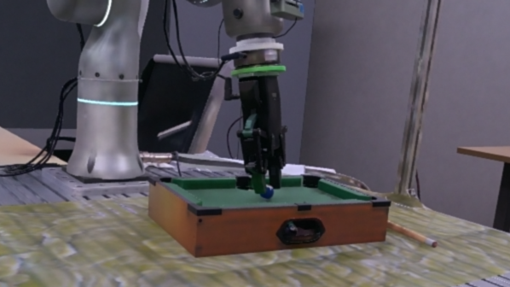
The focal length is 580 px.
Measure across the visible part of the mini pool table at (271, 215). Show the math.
True size ≈ 40.1 cm
Endpoints: (150, 217), (387, 214)
Apparent size = √((387 − 150)² + (217 − 214)²) = 237 px
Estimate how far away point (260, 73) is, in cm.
92.6
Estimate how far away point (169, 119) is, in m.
1.950
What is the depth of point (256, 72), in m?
0.925
